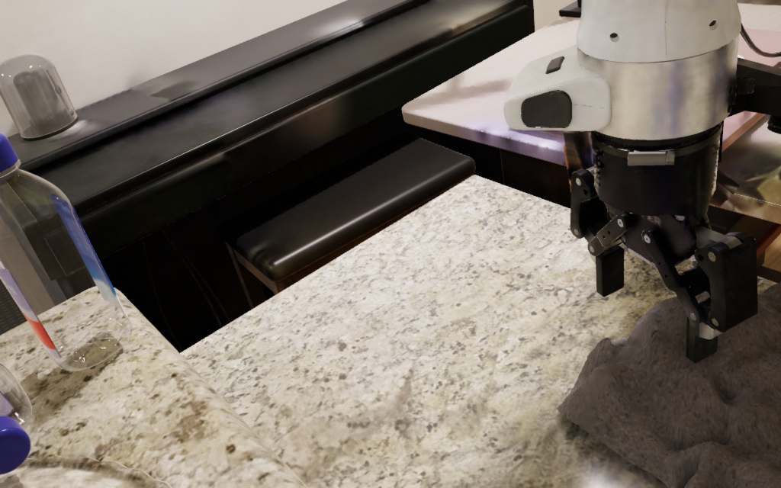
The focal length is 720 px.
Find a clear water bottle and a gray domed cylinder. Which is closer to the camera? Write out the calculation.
Clear water bottle: at (74, 278), depth ≈ 50.2 cm
Gray domed cylinder: at (35, 88), depth ≈ 150.5 cm
Depths: 50.2 < 150.5
Closer: clear water bottle
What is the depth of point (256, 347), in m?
0.709
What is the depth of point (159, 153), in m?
1.465
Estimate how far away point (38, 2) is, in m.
1.579
